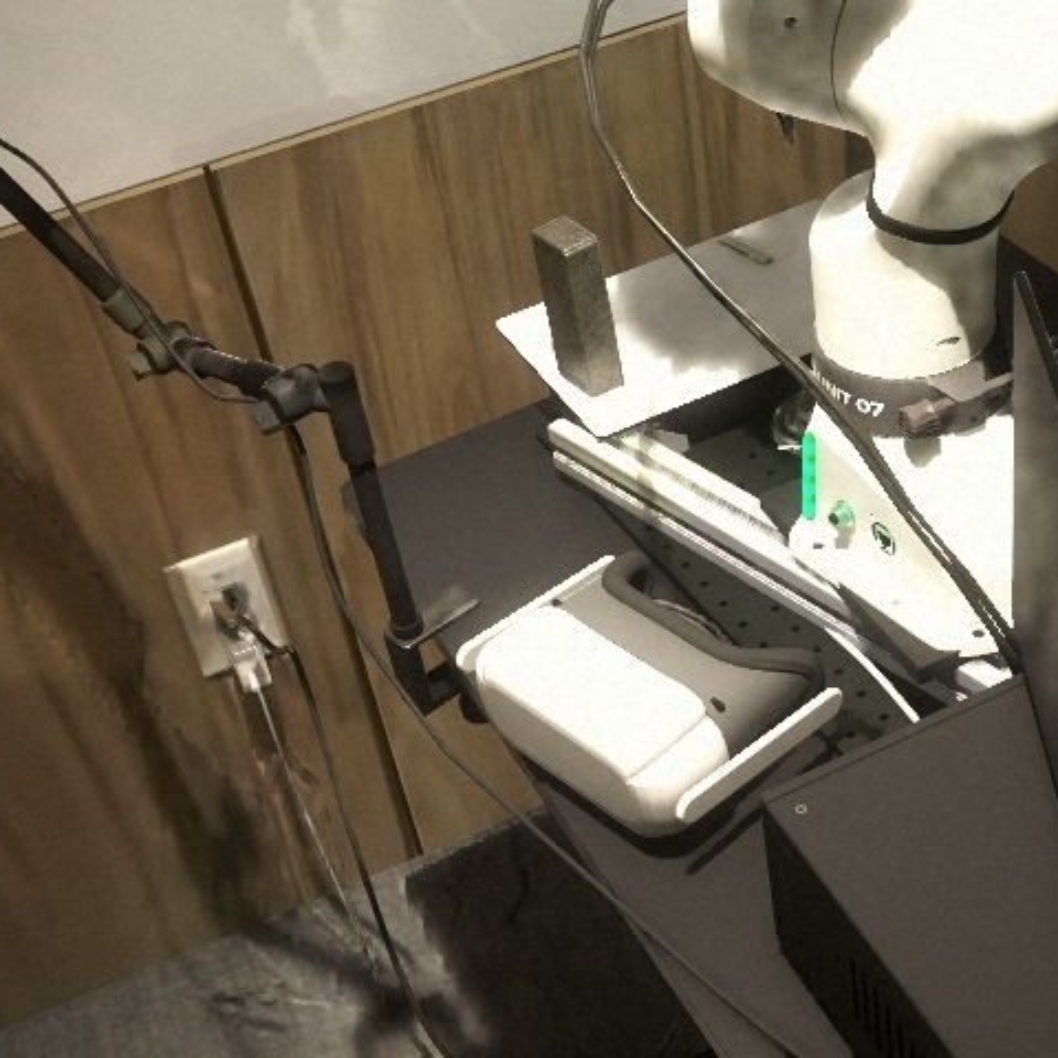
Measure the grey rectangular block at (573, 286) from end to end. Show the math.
True span: about 13.4 cm
Edge pixels: (559, 216), (595, 396)
Span in the image = sqrt((595 - 559)^2 + (396 - 216)^2) = 184 px
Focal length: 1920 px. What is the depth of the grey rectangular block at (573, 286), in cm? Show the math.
Depth = focal length * true span / span in the image = 1920 * 13.4 / 184 = 139.8 cm
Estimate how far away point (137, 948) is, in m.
2.07
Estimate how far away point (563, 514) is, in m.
1.41
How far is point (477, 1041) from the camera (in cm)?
196.9
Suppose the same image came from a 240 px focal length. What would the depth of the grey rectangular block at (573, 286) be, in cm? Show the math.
Depth = focal length * true span / span in the image = 240 * 13.4 / 184 = 17.5 cm
